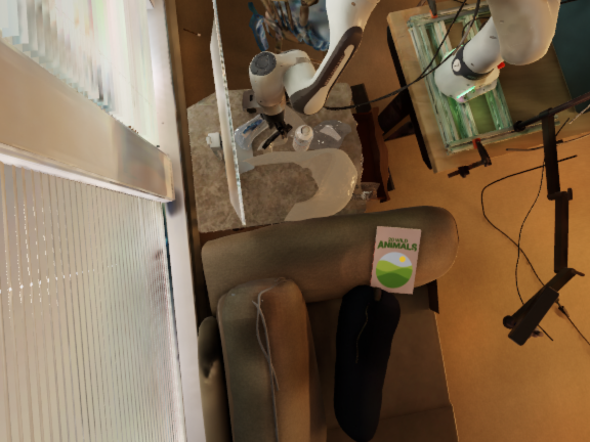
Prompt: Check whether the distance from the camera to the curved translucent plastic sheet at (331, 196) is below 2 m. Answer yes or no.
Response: Yes

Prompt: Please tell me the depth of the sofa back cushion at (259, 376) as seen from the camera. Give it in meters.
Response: 0.904 m

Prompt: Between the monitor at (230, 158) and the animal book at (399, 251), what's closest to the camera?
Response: The monitor

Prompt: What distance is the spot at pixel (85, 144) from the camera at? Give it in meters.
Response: 0.650 m

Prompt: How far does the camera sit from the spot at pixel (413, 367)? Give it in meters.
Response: 1.359 m

